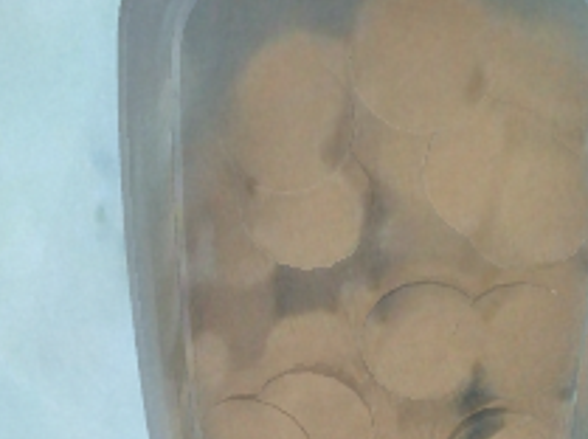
How far off is the spot at (586,417) from the filled container at (431,125) in centimeters?
5.0 centimetres.
At what distance from the camera does the filled container at (431,125) appear in centimeters?
8.9 centimetres.
Depth reading at the spot at (161,153) in centimeters?
9.5 centimetres.
What's the camera's distance to the spot at (586,417) in centimeters?
9.2 centimetres.
Estimate how far from the lens the spot at (150,63) is. In centimeters, please.
9.1 centimetres.
Camera-to-spot at (175,268) range in centimeters?
10.2 centimetres.
How far do you reckon the spot at (175,268) is from the spot at (150,63) in centimeters?
3.1 centimetres.
Checking: how far is the spot at (181,395) from my camera right now in centimeters?
10.6 centimetres.
